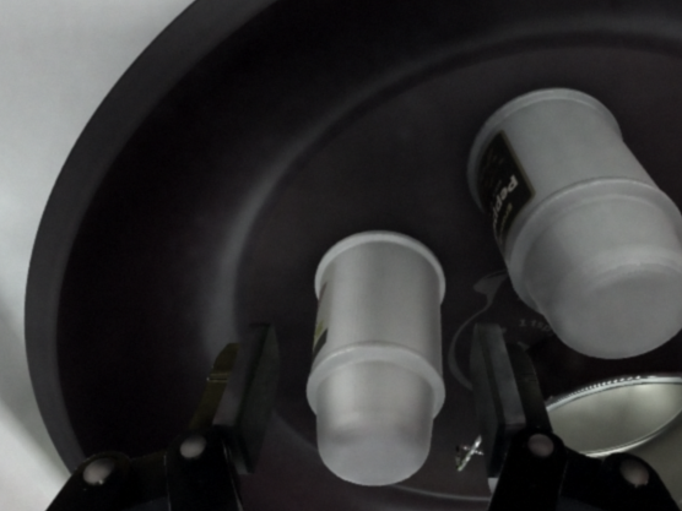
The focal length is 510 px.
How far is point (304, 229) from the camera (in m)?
0.172
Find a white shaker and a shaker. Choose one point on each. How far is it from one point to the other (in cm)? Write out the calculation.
White shaker: at (358, 284), depth ≈ 15.2 cm
Shaker: at (561, 211), depth ≈ 10.6 cm
Offset in the image plane ≈ 4.9 cm
Depth offset = 15.2 - 10.6 = 4.6 cm
Distance = √(offset in the image plane² + depth offset²) = √(4.9² + 4.6²) = 6.7 cm
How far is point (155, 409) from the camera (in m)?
0.187
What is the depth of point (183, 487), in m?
0.103
